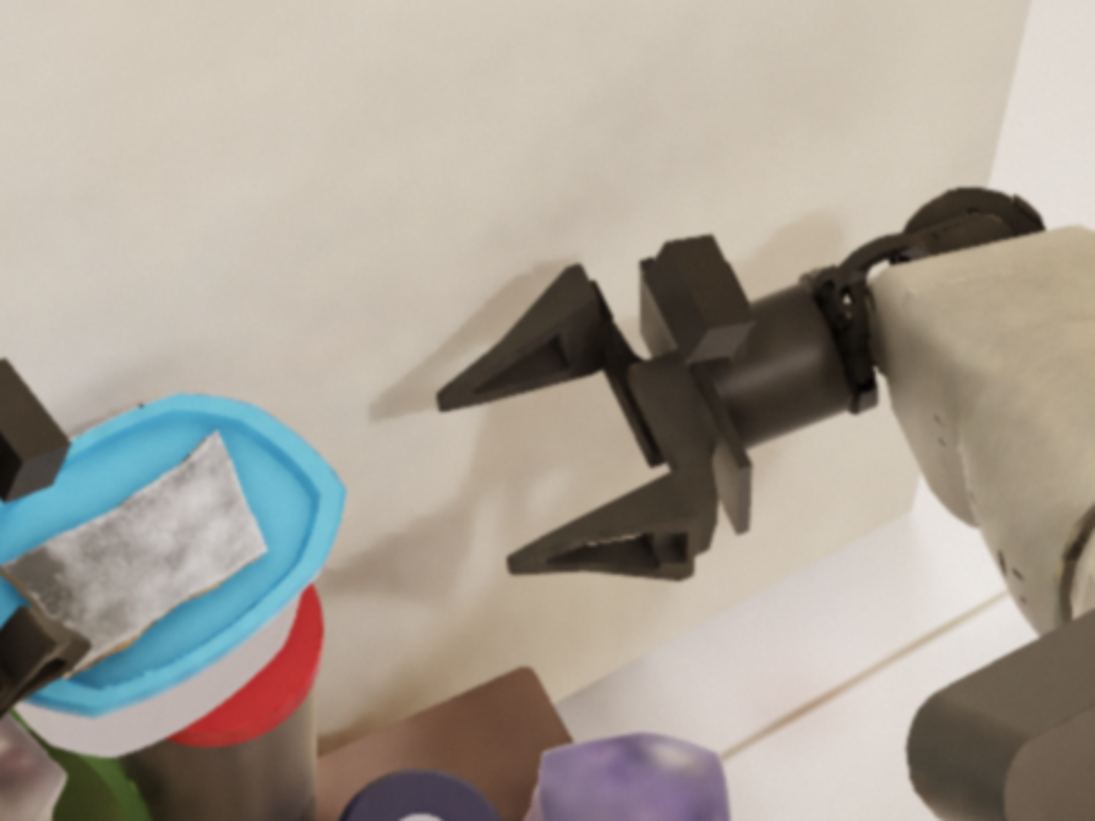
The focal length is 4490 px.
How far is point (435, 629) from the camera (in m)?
2.172
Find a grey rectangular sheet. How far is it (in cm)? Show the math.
Location: (134, 552)
Opposite edges: (112, 511), (173, 608)
Apparent size = √((173 - 112)² + (608 - 511)²) = 115 px
True size ≈ 4.7 cm
Depth = focal length × true size / apparent size = 4490 × 4.7 / 115 = 183.5 cm
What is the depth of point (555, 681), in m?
2.320
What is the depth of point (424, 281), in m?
1.848
